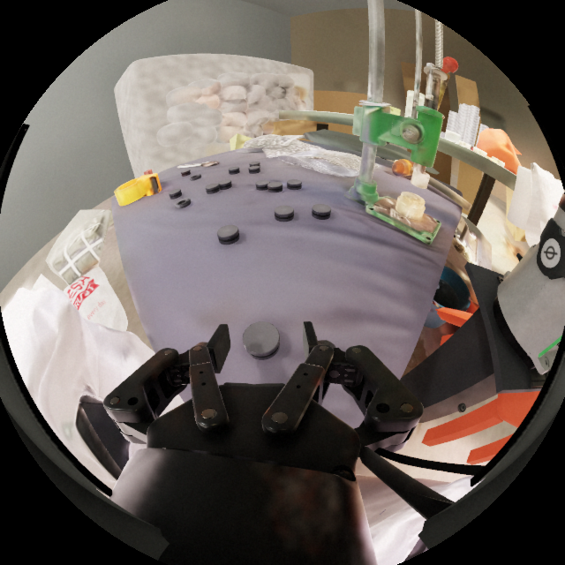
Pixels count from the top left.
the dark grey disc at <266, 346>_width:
1.3 in
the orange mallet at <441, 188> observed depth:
18.4 in
